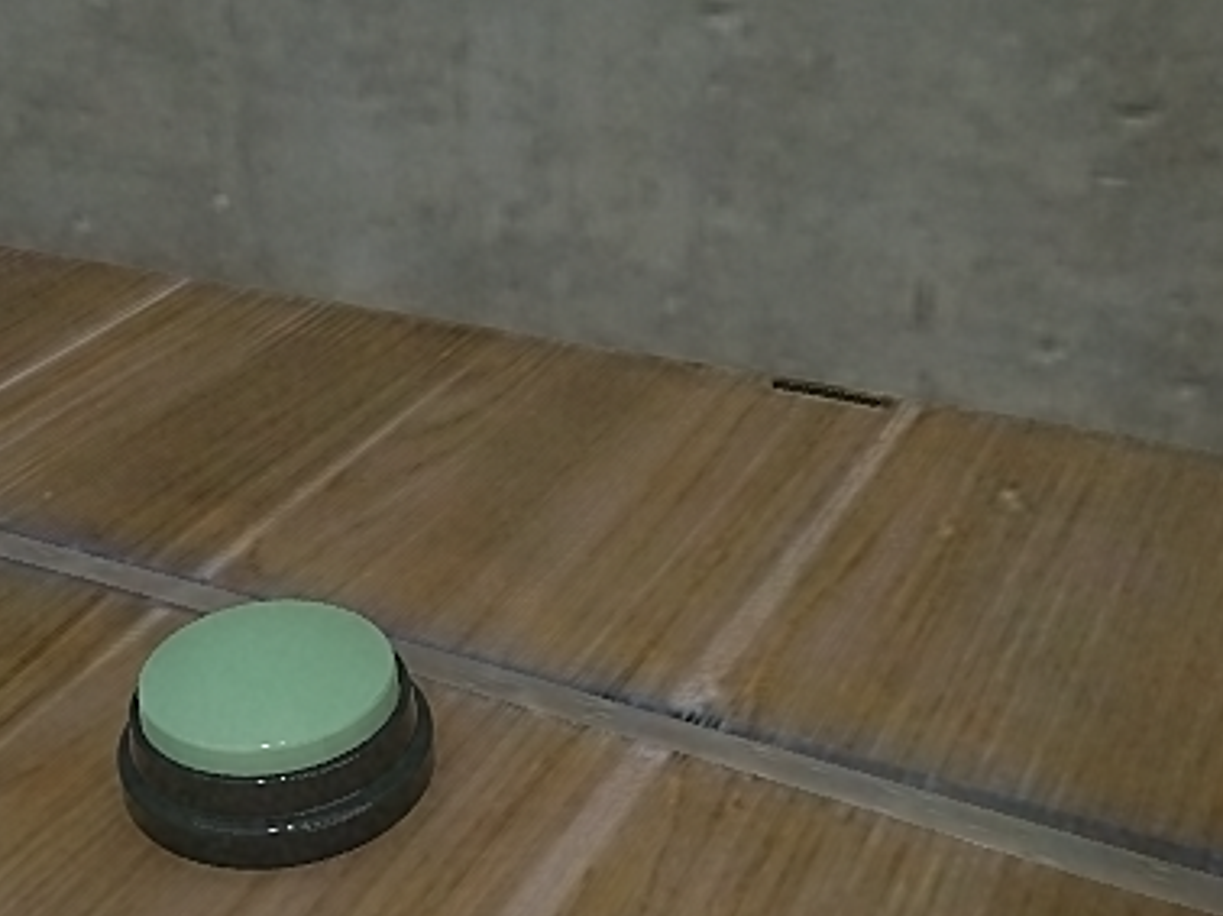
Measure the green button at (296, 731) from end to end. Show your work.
Actual size ~ 8.6 cm
Opposite edges: (116, 757), (429, 712)
Size in pixels = sqrt((429 - 116)**2 + (757 - 712)**2) = 316 px
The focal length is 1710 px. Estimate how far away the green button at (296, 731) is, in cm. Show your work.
Distance = focal length * actual size / size in pixels = 1710 * 8.6 / 316 = 46.5 cm
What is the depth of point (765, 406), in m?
0.65
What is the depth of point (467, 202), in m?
0.72
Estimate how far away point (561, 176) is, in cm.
69.6
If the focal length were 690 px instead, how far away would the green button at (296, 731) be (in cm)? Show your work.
Distance = focal length * actual size / size in pixels = 690 * 8.6 / 316 = 18.8 cm
